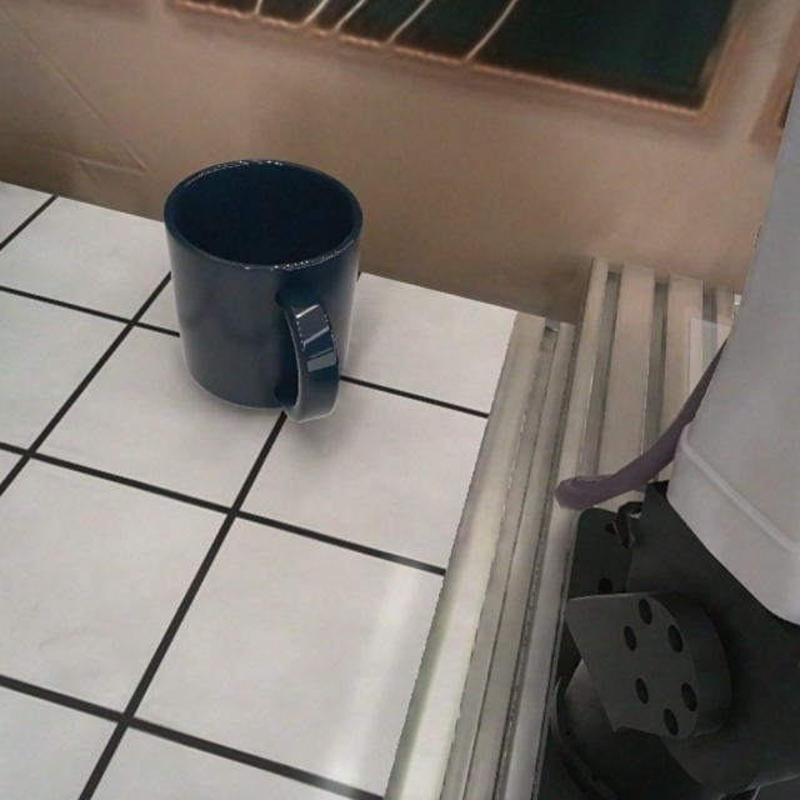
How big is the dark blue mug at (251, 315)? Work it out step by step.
Real span ≈ 12.0 cm
Opposite edges: (242, 405), (269, 160)
Span in the image = √((269 − 242)² + (405 − 160)²) = 246 px
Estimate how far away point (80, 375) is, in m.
0.43
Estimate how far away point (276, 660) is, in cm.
33.3
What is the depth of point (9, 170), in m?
0.63
